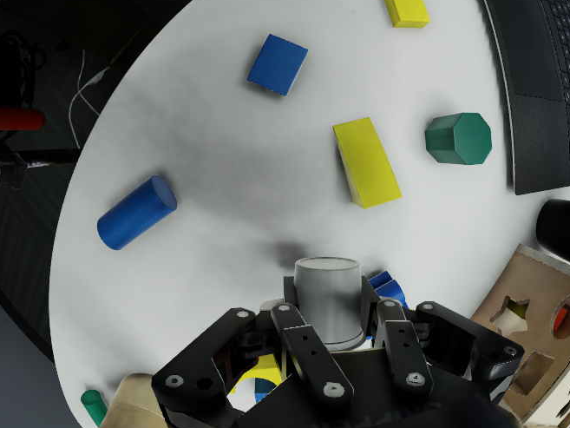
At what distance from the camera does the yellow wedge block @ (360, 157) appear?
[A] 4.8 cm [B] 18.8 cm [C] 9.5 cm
B
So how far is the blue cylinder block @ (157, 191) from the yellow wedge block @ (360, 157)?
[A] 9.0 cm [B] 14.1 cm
B
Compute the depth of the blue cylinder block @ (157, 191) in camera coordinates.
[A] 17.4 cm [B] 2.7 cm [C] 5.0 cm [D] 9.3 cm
A
